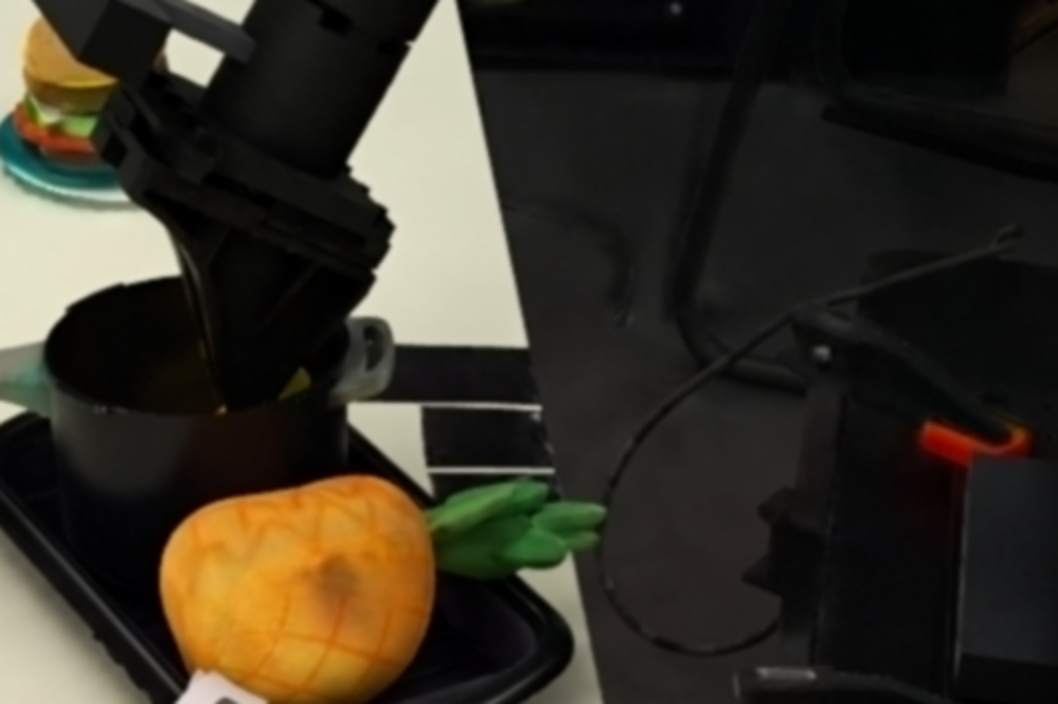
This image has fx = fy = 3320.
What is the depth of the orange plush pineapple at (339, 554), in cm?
114.9
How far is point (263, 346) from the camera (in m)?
1.204
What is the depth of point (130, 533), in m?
1.204
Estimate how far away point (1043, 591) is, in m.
1.191
